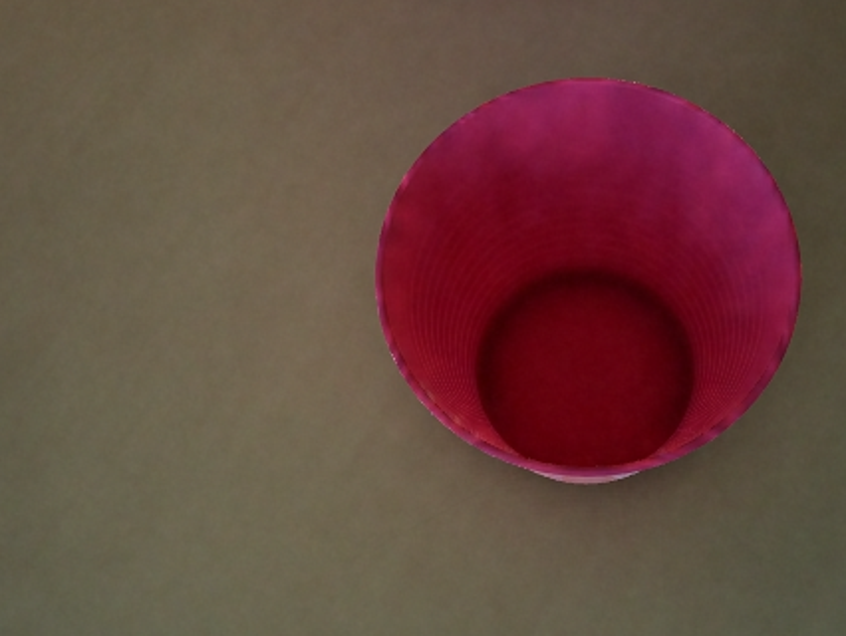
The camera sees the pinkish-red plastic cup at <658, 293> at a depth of 29cm.
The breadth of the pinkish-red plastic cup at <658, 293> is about 8cm.
